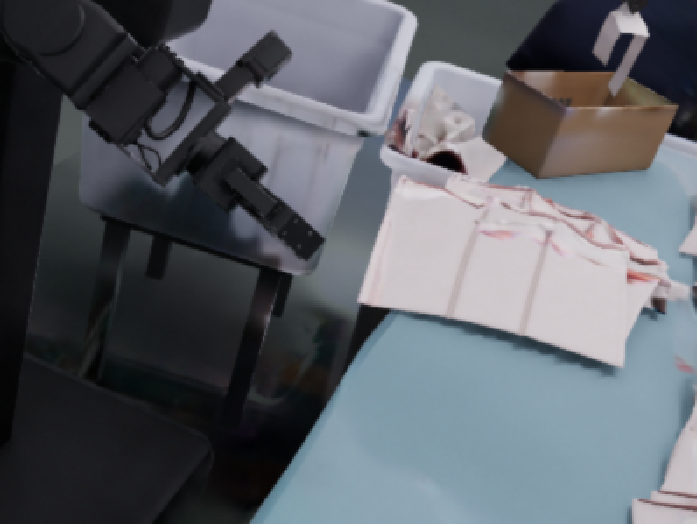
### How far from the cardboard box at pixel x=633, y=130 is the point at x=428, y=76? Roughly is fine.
0.8 m

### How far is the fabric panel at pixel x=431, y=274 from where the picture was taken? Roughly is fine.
1.2 m

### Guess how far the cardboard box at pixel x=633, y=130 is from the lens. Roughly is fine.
1.7 m

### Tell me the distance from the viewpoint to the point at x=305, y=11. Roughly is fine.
2.4 m

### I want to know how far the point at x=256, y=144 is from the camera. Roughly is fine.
1.8 m

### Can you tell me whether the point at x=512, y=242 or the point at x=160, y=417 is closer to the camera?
The point at x=512, y=242

